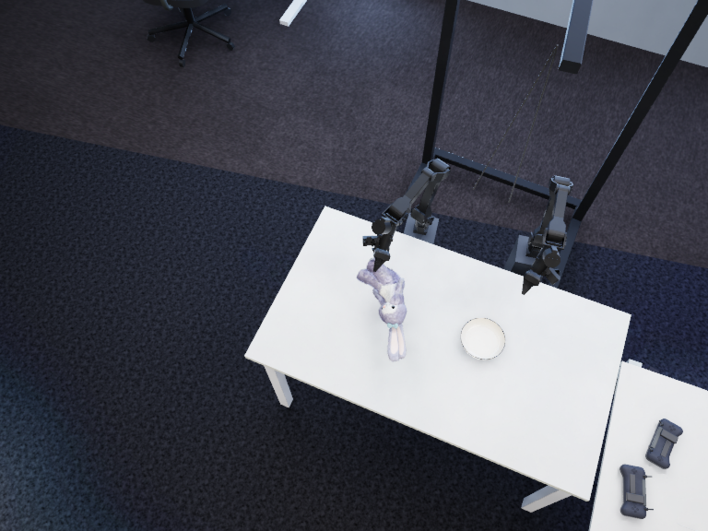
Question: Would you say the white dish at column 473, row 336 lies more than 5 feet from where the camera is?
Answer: yes

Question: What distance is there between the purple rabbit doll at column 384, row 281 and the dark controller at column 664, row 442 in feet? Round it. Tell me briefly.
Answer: roughly 4 feet

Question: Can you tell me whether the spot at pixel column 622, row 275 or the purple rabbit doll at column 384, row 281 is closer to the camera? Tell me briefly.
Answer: That's the purple rabbit doll at column 384, row 281.

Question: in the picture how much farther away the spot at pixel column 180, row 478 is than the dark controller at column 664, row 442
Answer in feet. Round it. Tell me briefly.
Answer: My estimate is 2 feet.

